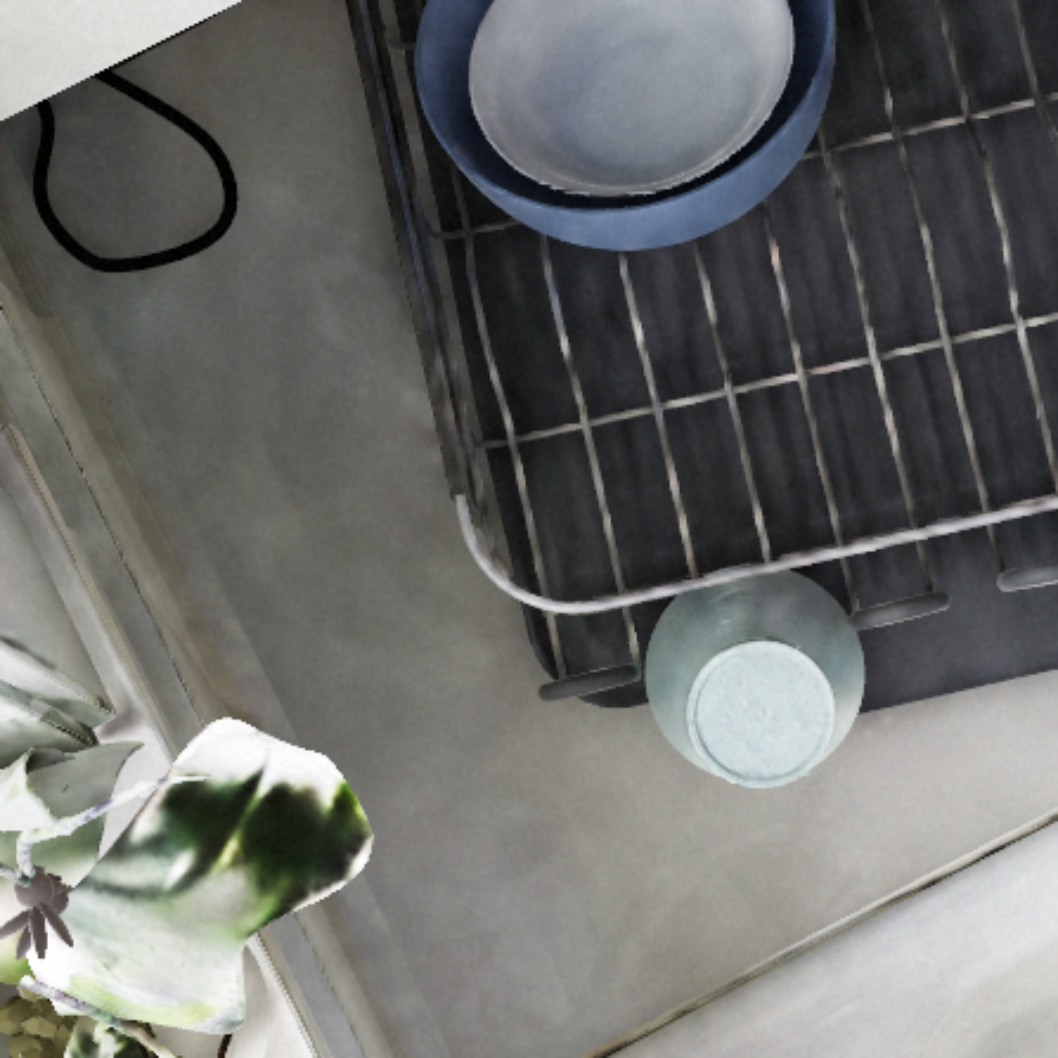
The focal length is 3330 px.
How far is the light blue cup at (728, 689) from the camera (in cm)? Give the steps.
True size ~ 8.7 cm
Opposite edges: (651, 709), (863, 656)
Apparent size = sqrt((863 - 651)**2 + (709 - 656)**2) = 219 px
Distance from the camera = focal length * true size / apparent size = 3330 * 8.7 / 219 = 132.3 cm
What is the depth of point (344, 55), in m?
1.445
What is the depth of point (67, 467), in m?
1.319
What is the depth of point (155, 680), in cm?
130.3
